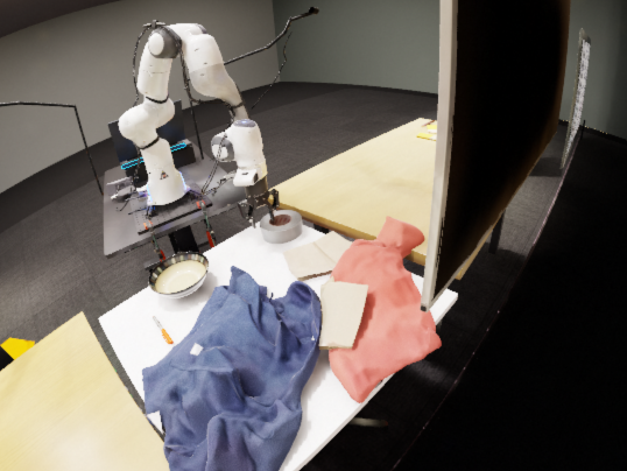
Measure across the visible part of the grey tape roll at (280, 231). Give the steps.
Actual span ≈ 14.5 cm
Opposite edges: (260, 226), (302, 226)
Apparent span = 302 - 260 = 42 px
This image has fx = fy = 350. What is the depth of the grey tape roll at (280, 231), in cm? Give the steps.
Distance = focal length × actual span / apparent span = 350 × 14.5 / 42 = 120.8 cm
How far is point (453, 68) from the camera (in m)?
0.394
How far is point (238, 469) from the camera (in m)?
0.507
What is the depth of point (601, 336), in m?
1.552
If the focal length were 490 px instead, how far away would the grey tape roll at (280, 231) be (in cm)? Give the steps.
Distance = focal length × actual span / apparent span = 490 × 14.5 / 42 = 169.2 cm
